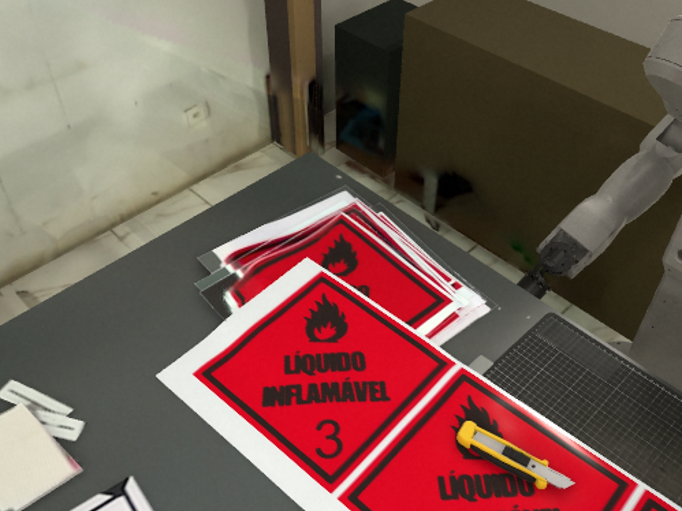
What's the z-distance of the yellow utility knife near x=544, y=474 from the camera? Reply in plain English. It's roughly 965 mm from the lens.
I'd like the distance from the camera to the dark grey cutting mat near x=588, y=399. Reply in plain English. 1071 mm or so.
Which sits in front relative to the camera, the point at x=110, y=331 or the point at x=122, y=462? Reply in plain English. The nearer one is the point at x=122, y=462.
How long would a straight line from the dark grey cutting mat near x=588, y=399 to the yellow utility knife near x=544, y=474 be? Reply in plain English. Estimated: 165 mm.
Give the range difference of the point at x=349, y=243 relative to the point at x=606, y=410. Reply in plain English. Looks like 241 mm.
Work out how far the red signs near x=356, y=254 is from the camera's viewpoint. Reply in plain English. It's roughly 1280 mm from the lens.
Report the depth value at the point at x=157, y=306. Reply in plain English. Maybe 1208 mm.
